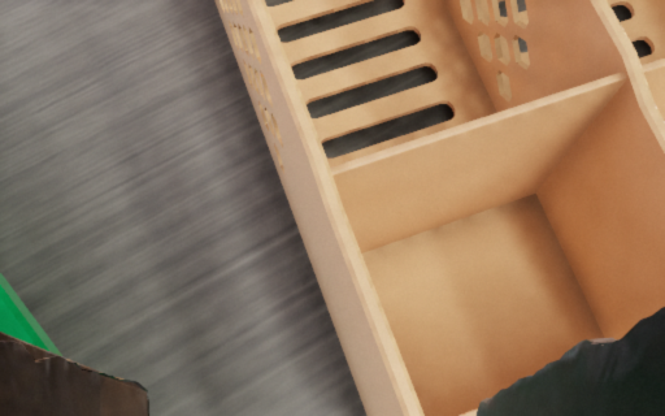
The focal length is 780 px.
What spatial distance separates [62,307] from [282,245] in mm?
75

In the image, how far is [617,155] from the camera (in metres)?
0.205

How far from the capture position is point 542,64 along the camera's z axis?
0.753ft

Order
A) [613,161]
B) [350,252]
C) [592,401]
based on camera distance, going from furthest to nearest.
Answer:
[613,161], [350,252], [592,401]

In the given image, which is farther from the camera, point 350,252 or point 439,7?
point 439,7

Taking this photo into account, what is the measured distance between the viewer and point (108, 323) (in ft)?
0.833

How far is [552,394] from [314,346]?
0.190 metres

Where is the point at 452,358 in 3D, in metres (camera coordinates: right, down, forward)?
(0.038, 0.047, 0.245)

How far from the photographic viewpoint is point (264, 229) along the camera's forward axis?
0.873 feet

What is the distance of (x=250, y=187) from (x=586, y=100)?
4.80 inches

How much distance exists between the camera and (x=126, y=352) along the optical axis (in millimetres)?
251

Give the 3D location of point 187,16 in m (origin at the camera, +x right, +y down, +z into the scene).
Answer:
(-0.055, -0.072, 0.293)

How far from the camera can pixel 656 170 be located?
0.622 feet

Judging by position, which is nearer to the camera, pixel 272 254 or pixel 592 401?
pixel 592 401

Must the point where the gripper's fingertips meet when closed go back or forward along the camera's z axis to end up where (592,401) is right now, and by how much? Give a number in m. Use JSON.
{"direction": "back", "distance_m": 0.038}

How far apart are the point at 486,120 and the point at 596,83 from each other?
29 millimetres

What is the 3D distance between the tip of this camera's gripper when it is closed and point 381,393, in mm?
102

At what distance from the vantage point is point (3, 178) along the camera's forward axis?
0.884ft

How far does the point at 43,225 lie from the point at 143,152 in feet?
0.137

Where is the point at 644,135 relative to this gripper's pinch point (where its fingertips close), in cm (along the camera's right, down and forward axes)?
(7.7, -3.8, 9.4)

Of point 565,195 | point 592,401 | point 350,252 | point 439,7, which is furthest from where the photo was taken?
point 439,7

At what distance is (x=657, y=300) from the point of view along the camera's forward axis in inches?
8.23

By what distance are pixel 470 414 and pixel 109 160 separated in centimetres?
16.5

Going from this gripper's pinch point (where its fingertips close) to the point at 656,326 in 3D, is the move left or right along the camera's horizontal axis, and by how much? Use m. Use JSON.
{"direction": "right", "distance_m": 0.020}

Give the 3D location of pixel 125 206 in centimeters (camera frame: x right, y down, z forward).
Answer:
(-7.1, -0.1, 26.7)

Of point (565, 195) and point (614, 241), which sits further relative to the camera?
point (565, 195)

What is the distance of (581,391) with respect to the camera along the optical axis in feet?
0.198
